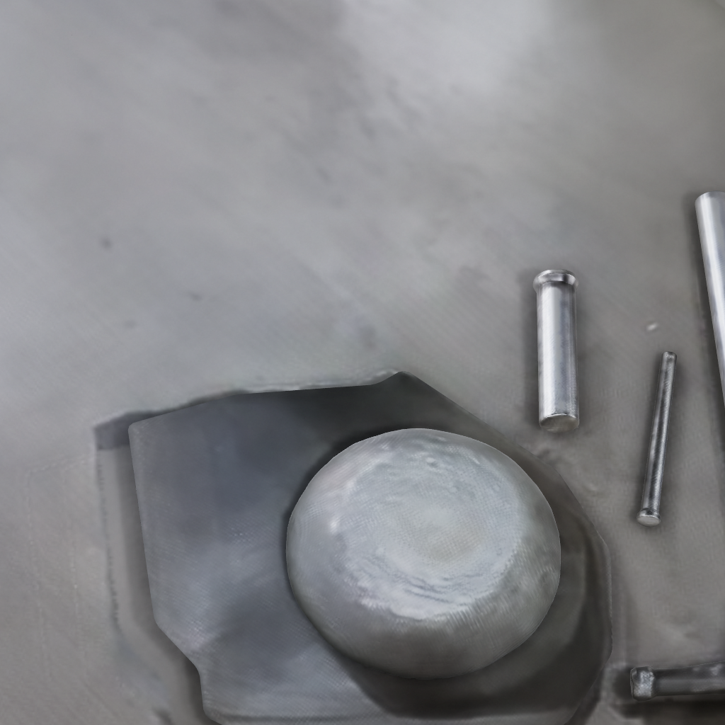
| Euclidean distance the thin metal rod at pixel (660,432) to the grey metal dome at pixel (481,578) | 0.2 metres |
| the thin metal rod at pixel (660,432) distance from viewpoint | 1.6 metres |
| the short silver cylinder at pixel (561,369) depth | 1.6 metres |
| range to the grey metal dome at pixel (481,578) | 1.5 metres |
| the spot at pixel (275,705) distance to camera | 1.5 metres |
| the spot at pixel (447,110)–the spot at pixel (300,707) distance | 0.5 metres |
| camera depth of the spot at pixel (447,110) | 1.7 metres |
